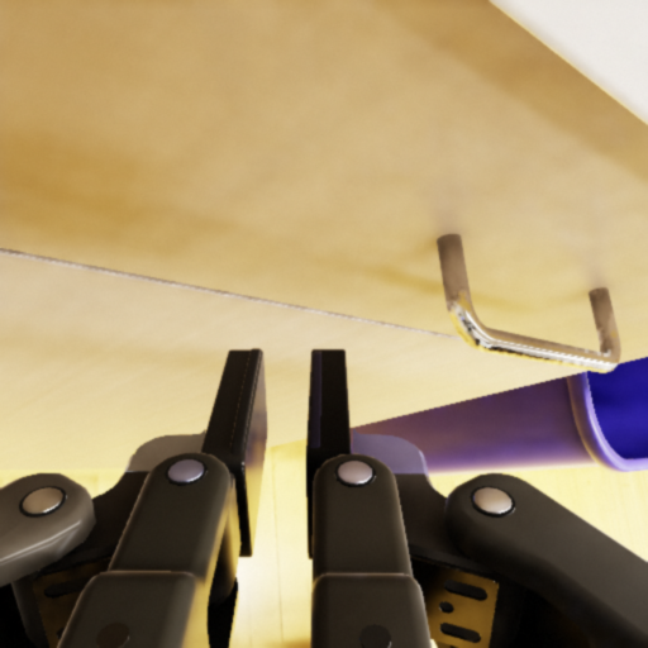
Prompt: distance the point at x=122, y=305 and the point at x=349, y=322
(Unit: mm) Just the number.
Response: 98

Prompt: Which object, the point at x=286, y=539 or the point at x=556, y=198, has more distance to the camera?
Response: point at x=286, y=539

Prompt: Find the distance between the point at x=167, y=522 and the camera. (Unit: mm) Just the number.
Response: 80

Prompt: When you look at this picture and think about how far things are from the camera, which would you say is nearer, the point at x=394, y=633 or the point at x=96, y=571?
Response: point at x=394, y=633

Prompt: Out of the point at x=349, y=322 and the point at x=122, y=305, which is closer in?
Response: point at x=122, y=305

